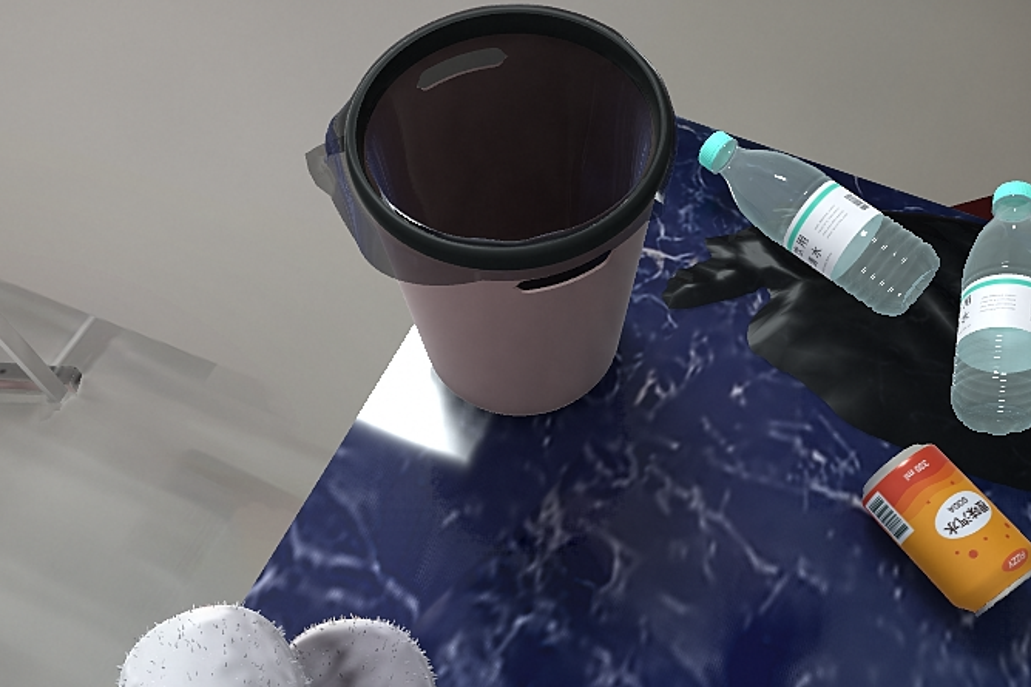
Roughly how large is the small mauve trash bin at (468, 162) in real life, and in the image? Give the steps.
Real size ~ 25.2 cm
Opposite edges: (422, 26), (620, 337)
Size in pixels = sqrt((620 - 422)**2 + (337 - 26)**2) = 369 px
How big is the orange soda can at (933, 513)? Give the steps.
Real size ~ 11.5 cm
Opposite edges: (886, 464), (1010, 592)
Size in pixels = sqrt((1010 - 886)**2 + (592 - 464)**2) = 178 px
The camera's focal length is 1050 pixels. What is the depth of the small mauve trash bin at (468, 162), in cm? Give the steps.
Distance from the camera = focal length * real size / size in pixels = 1050 * 25.2 / 369 = 71.7 cm
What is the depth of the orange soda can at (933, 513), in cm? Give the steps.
Distance from the camera = focal length * real size / size in pixels = 1050 * 11.5 / 178 = 67.8 cm
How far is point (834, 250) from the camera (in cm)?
81.4
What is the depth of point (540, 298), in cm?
65.3
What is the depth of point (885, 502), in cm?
73.5
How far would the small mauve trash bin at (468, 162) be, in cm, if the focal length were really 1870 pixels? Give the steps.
Distance from the camera = focal length * real size / size in pixels = 1870 * 25.2 / 369 = 127.7 cm
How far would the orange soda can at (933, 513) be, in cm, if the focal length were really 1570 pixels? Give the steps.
Distance from the camera = focal length * real size / size in pixels = 1570 * 11.5 / 178 = 101.4 cm
